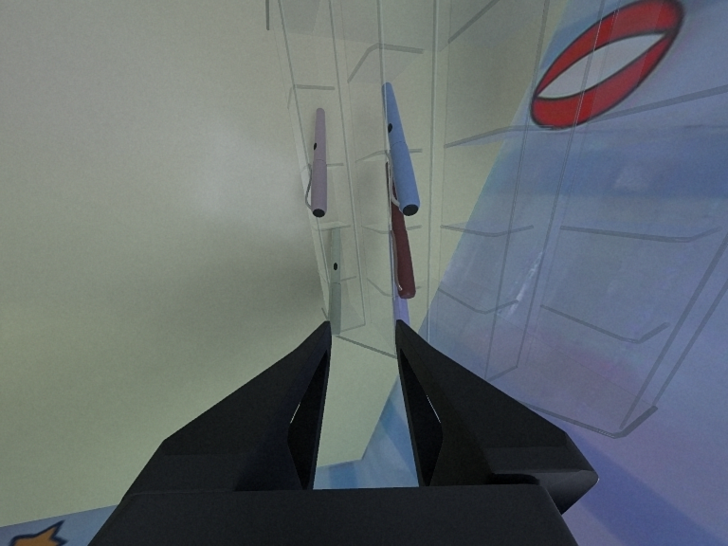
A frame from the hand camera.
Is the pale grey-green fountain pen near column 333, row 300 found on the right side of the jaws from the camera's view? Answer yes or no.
No

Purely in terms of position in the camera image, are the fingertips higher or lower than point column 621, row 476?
Higher

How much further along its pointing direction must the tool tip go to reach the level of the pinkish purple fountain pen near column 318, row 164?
Roughly 12.0 centimetres

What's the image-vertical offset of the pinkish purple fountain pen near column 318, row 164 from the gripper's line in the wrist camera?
Up by 8.0 centimetres

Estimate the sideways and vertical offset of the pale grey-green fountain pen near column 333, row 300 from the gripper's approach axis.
Left by 3.1 centimetres, then down by 4.9 centimetres

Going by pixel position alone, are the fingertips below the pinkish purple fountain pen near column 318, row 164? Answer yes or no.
Yes

